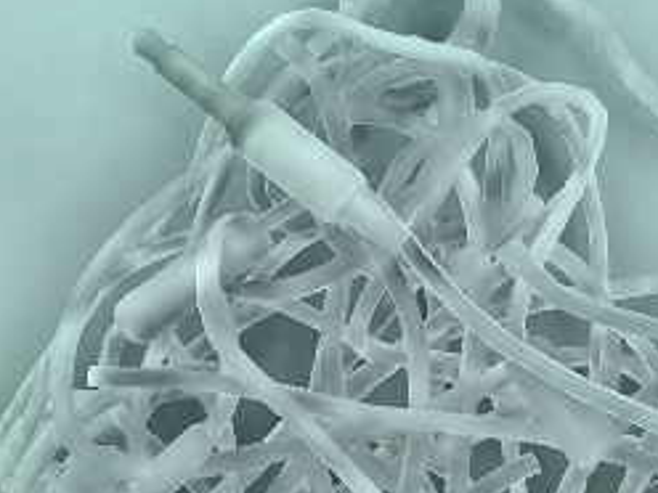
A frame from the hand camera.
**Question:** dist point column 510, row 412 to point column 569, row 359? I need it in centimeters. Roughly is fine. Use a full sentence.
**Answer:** Point column 510, row 412 and point column 569, row 359 sit about 2 cm from each other.

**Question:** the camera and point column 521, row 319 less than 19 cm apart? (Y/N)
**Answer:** Y

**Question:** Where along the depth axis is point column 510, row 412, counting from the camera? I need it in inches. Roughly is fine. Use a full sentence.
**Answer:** The distance between the lens and point column 510, row 412 is 5 in.

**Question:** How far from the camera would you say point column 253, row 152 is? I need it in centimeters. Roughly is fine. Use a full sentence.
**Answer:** Looking through the camera, point column 253, row 152 is about 11 cm away.

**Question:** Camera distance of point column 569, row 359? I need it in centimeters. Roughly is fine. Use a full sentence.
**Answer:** The distance between the lens and point column 569, row 359 is 14 cm.

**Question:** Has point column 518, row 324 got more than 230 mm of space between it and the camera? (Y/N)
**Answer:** N

